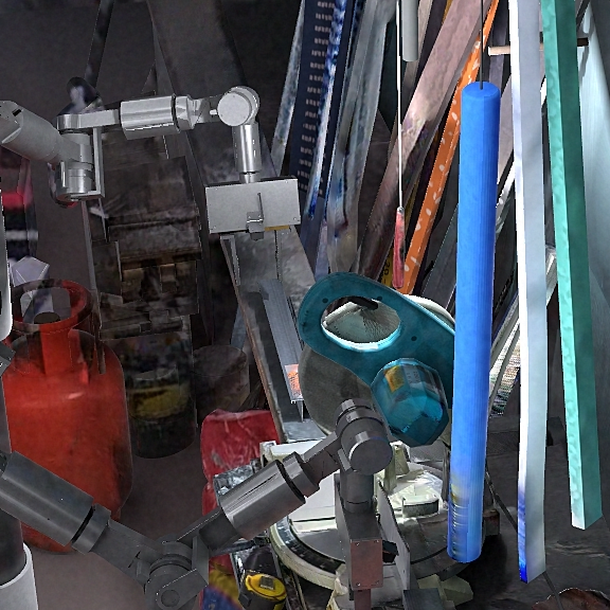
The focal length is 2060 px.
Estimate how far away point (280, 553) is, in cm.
321.3
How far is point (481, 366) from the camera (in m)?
2.525
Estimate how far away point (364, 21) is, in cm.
428.9
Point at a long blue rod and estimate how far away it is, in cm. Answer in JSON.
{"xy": [471, 143], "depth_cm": 234.5}
